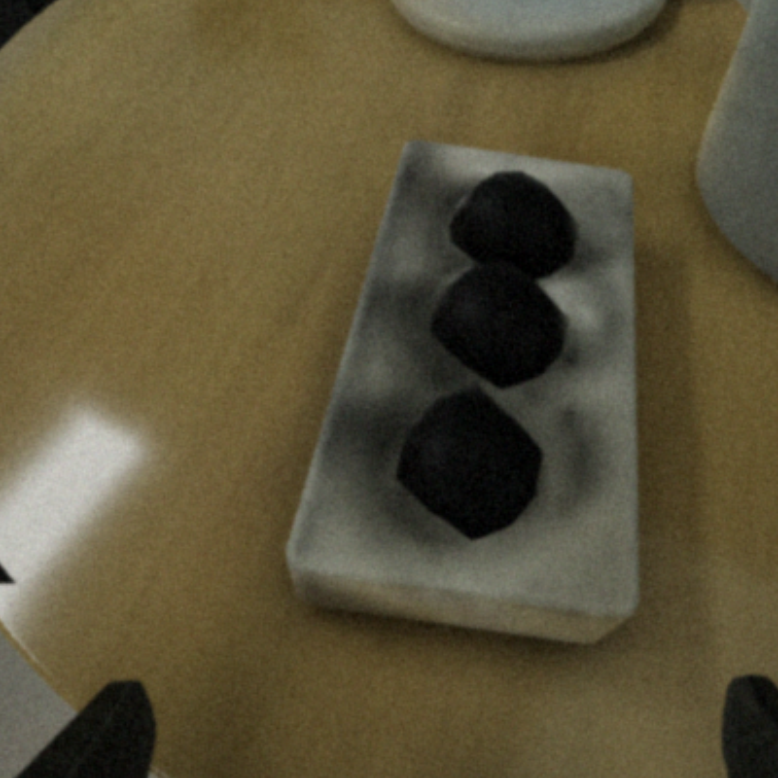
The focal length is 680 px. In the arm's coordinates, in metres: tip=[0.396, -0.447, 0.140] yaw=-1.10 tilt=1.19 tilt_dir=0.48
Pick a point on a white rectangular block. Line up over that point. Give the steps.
White rectangular block: at (413, 477)
Going straight down, the gripper lands at: (441, 746)
Gap right in the picture ≈ -0.006 m
Gap up in the picture ≈ 0.052 m
Picture right, in the arm's axes = (cos(yaw), sin(yaw)) = (cos(-1.10), sin(-1.10)) = (0.454, -0.891)
Picture up, in the arm's axes = (-sin(yaw), cos(yaw)) = (0.891, 0.454)
Move = gap right · picture right + gap up · picture up = -0.006 · (0.454, -0.891) + 0.052 · (0.891, 0.454) = (0.044, 0.029) m
New position = tip + move = (0.396, -0.447) + (0.044, 0.029) = (0.440, -0.418) m
Length of the move = √(0.044² + 0.029²) = 0.053 m
Lined up already (within 0.02 m)? 0.053 ≥ 0.02, so no
